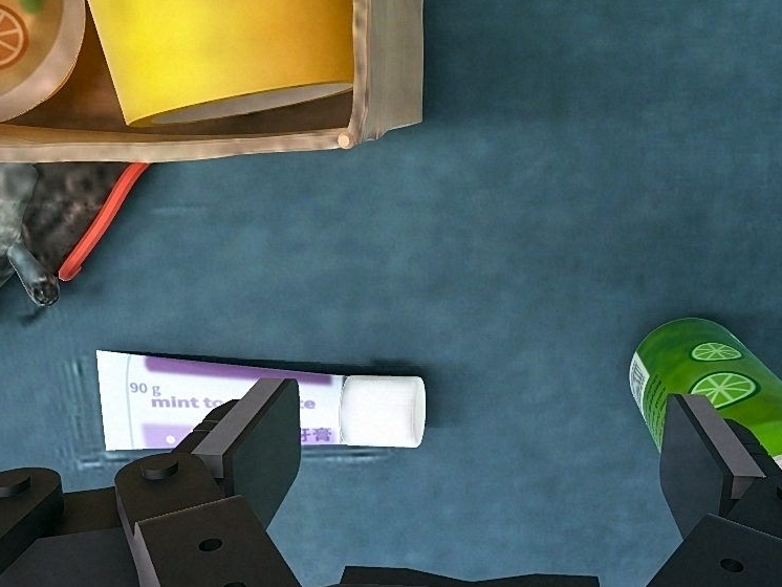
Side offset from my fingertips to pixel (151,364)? Left 16.5 centimeters
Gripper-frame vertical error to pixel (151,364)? Down 5.3 centimeters
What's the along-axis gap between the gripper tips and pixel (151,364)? 18.1 centimeters
